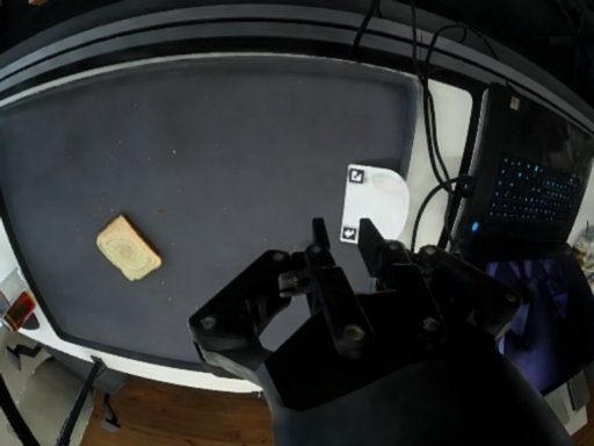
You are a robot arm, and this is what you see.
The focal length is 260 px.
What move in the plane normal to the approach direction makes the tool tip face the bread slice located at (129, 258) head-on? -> left by 31.2 cm; down by 14.0 cm
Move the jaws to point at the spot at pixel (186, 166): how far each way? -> left by 17.7 cm; up by 0.6 cm
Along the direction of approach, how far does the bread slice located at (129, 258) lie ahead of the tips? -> 17.8 cm
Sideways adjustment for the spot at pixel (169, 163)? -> left by 20.1 cm
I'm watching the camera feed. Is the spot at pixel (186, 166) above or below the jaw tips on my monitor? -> above
